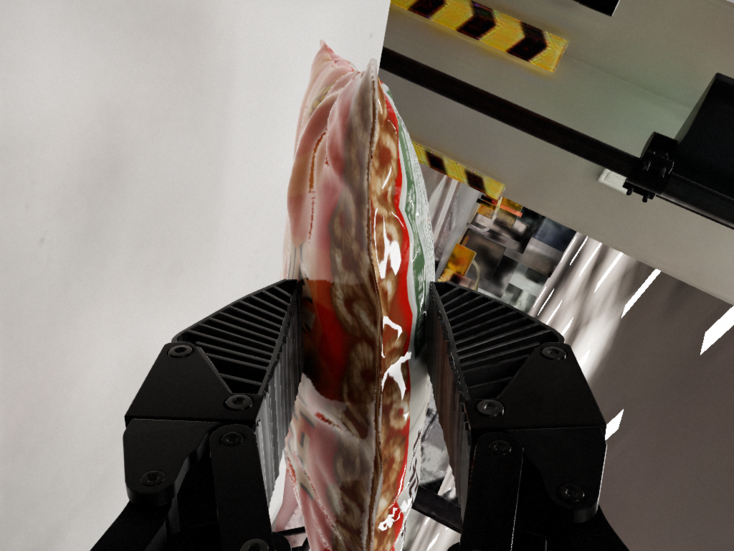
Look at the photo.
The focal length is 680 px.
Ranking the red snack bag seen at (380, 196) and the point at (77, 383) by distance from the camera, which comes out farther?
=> the point at (77, 383)
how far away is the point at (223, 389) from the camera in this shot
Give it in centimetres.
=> 13.4 centimeters
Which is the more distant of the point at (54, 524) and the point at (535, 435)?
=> the point at (54, 524)
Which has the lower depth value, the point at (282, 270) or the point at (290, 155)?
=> the point at (282, 270)
